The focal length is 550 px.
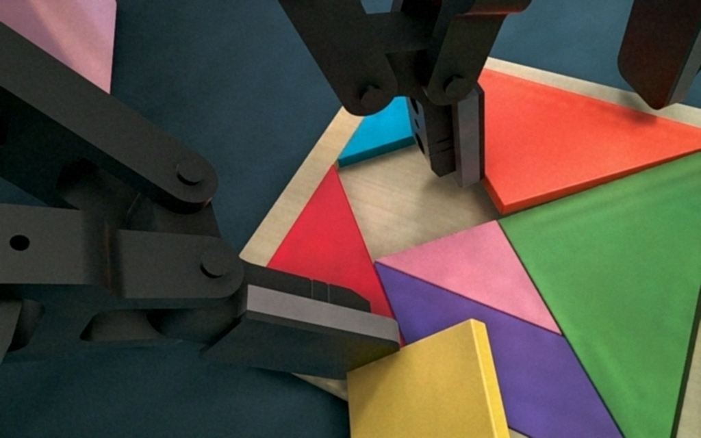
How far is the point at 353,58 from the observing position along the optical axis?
104 millimetres

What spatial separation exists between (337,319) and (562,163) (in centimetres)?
8.4

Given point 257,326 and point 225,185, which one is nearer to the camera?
point 257,326

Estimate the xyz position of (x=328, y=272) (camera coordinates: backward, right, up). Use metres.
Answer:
(-0.146, -0.006, -0.014)

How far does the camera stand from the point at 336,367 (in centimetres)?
12.1

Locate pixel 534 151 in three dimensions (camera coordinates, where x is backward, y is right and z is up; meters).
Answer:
(-0.157, 0.052, 0.019)

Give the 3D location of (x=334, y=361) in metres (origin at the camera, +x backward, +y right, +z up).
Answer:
(-0.118, -0.003, -0.030)

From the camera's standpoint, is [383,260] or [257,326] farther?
[383,260]

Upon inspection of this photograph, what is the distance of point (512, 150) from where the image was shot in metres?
0.158

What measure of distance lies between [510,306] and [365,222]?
4.7cm

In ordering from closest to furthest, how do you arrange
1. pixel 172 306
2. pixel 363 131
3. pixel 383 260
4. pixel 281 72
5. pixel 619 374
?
pixel 172 306 < pixel 619 374 < pixel 383 260 < pixel 363 131 < pixel 281 72

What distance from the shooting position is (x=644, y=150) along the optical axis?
0.508 ft

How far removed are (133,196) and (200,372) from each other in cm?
5.1

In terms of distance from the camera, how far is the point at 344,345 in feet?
0.364

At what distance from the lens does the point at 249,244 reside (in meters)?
0.154

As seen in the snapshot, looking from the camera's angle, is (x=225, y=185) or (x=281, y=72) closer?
(x=225, y=185)

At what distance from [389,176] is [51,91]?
0.096 m

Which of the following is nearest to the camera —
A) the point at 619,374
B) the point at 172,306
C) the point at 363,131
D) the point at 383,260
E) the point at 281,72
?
the point at 172,306

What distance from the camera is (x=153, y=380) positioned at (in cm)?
14.2

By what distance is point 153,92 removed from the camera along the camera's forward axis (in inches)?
8.05

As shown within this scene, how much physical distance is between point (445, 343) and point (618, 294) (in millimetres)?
54

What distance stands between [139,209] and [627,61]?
140mm

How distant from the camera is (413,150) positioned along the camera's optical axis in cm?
17.2
